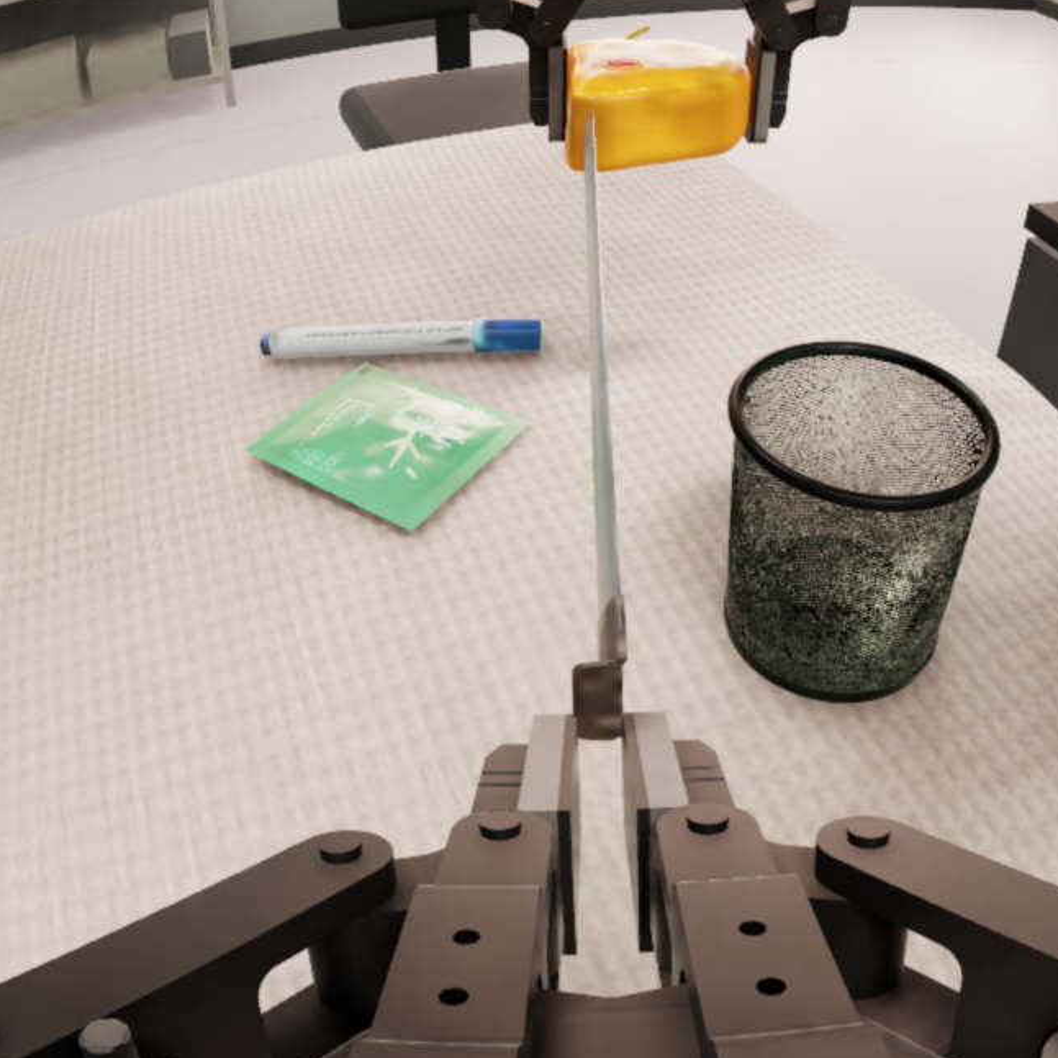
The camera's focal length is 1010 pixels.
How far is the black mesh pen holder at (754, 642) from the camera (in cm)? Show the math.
Physical size ≈ 12.1 cm
Edge pixels: (859, 702), (865, 342)
Size in pixels = √((865 - 859)² + (702 - 342)²) = 360 px
Distance = focal length · physical size / size in pixels = 1010 · 12.1 / 360 = 33.9 cm
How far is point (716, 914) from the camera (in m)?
0.087
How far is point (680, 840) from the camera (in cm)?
11.1
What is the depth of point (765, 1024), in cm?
7.0
